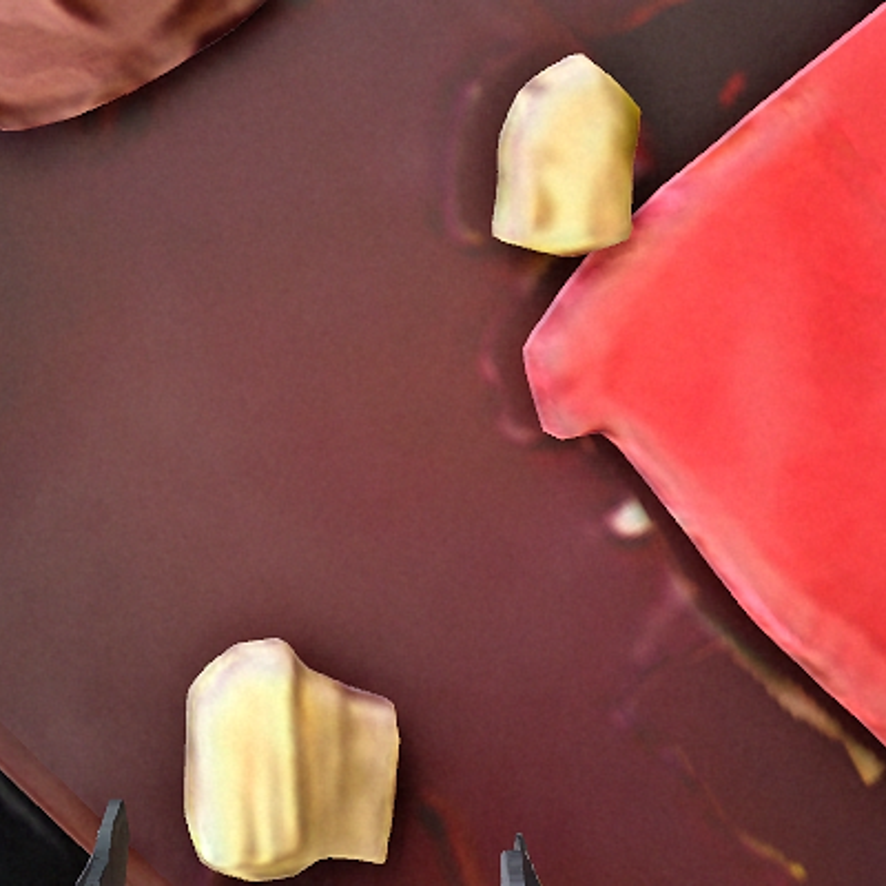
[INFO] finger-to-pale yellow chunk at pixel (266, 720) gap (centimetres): 2.0
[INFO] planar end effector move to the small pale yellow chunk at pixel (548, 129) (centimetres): right: 2.5, up: 5.6
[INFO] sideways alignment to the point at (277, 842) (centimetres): left: 0.4
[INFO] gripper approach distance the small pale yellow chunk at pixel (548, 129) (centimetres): 4.8
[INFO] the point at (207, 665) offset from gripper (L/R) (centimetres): left: 1.3
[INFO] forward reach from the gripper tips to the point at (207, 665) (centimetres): 2.7
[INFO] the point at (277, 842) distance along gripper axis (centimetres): 1.3
